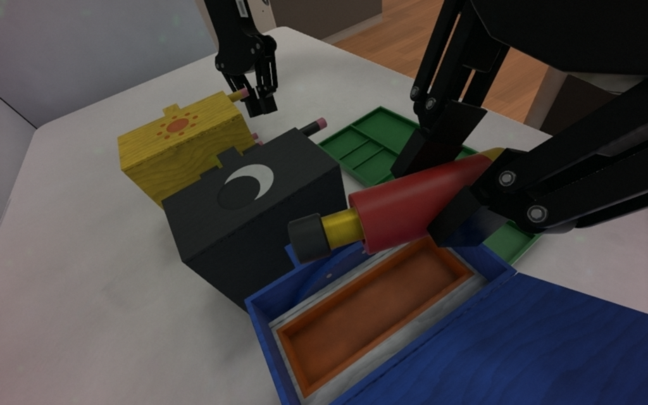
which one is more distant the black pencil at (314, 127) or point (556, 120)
Point (556, 120)
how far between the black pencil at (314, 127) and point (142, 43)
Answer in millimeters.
Roughly 609 millimetres
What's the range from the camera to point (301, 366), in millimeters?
Roughly 120 millimetres
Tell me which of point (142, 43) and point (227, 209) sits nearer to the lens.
Point (227, 209)
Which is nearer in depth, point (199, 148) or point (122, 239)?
Point (199, 148)
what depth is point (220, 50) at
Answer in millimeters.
Roughly 313 millimetres
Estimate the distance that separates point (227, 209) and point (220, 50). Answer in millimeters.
Roughly 255 millimetres
